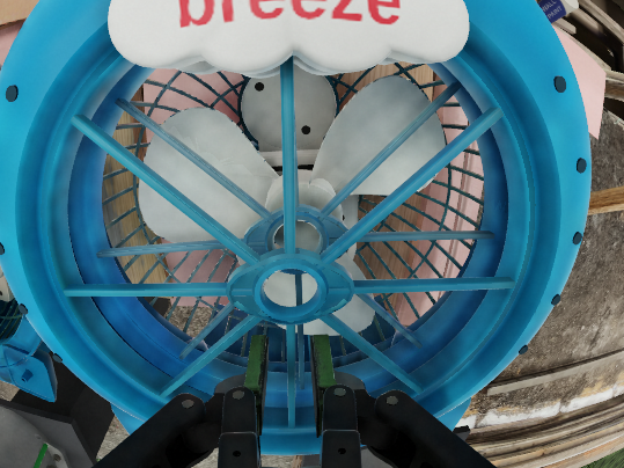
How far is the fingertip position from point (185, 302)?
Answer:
Around 7.2 in
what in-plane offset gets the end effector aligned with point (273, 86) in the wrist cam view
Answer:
Left: 0.4 in and up: 5.3 in
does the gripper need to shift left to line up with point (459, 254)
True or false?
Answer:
False
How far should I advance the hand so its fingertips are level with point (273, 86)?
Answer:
Around 3.1 in
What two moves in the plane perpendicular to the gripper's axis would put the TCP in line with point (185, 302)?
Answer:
Left: 4.0 in and down: 1.9 in
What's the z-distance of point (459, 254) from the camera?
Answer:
Around 11.6 in
